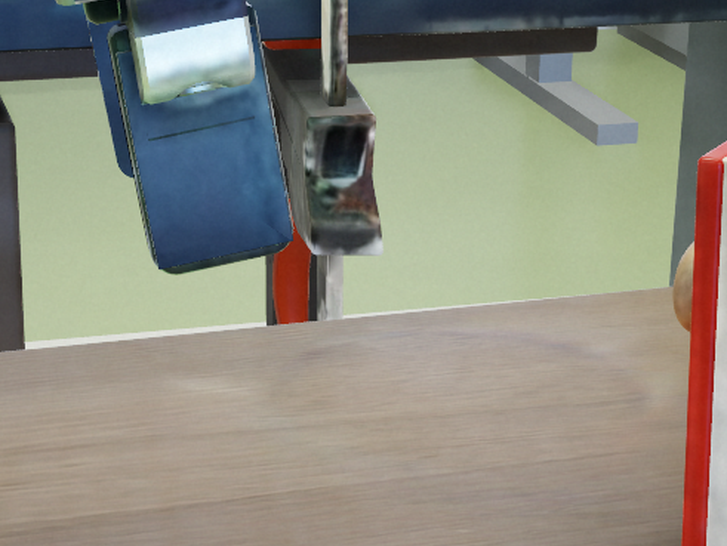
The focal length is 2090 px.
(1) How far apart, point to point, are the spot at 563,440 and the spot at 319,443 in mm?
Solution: 59 mm.
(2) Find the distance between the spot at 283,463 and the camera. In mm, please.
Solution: 488 mm.
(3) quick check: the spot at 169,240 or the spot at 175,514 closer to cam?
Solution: The spot at 169,240.
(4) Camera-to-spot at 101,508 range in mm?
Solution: 463 mm.
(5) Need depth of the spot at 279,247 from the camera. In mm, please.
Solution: 313 mm.
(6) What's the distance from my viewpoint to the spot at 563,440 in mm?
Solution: 505 mm.
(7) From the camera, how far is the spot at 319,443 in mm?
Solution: 500 mm.
